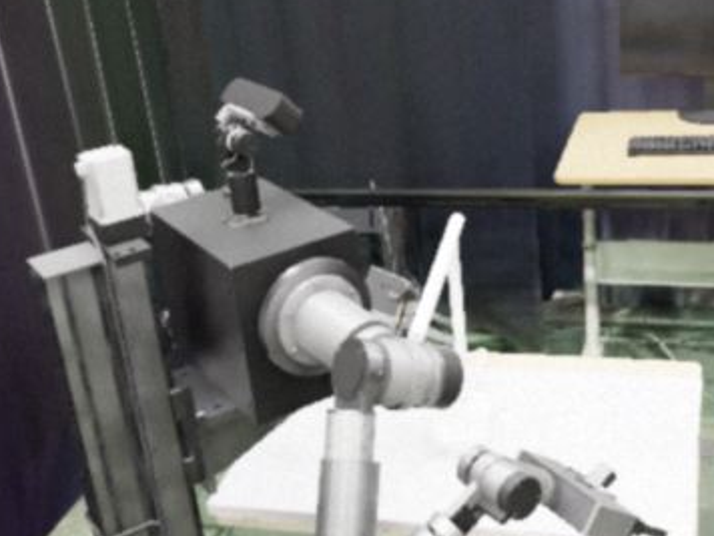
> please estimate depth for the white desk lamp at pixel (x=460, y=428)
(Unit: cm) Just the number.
194
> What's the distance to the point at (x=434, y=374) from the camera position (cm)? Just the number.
124
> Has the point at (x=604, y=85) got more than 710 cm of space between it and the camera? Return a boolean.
false
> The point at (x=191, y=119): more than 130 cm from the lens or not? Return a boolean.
true
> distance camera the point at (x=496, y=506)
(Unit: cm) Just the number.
125
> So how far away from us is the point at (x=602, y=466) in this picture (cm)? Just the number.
143
